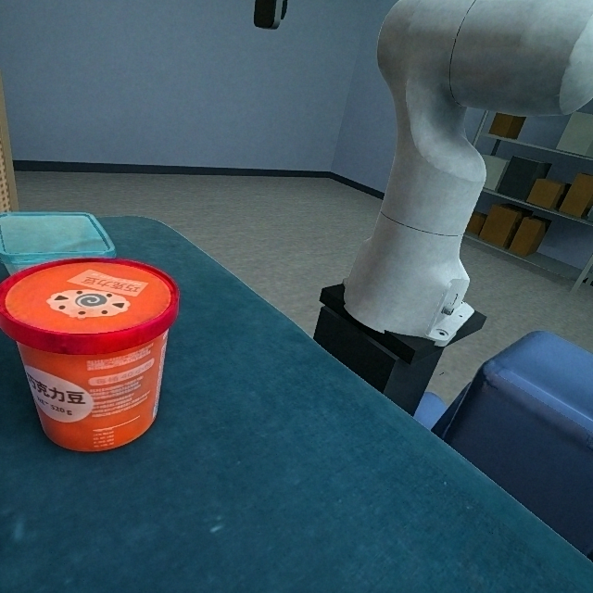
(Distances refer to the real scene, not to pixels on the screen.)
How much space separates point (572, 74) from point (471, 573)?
410 millimetres

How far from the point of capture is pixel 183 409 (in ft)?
1.185

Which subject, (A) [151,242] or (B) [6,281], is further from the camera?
(A) [151,242]

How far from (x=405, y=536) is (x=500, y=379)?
25.8cm

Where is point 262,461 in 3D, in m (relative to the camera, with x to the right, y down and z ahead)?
(-0.028, 0.137, 0.328)

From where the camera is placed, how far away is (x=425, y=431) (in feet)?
1.304

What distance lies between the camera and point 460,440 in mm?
526

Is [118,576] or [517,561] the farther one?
[517,561]

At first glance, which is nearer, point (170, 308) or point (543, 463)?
point (170, 308)

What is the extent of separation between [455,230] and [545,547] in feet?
1.053

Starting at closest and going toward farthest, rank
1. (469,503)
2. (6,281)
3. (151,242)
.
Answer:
(6,281) → (469,503) → (151,242)

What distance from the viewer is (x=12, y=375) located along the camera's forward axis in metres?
0.356

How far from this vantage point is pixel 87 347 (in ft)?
0.806

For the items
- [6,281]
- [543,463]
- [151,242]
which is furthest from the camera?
[151,242]

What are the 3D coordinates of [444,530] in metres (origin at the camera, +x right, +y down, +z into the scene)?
(0.114, 0.180, 0.306)

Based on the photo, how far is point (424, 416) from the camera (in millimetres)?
935

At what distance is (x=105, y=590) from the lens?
0.230m

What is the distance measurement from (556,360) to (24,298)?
58.4 cm

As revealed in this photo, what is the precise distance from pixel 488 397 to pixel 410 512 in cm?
23.2

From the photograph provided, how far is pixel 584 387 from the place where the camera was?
472mm

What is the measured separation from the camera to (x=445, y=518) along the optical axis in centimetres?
31.5

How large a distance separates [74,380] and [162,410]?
107 mm

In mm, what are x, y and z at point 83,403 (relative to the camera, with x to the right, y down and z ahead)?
(-148, 74, 275)
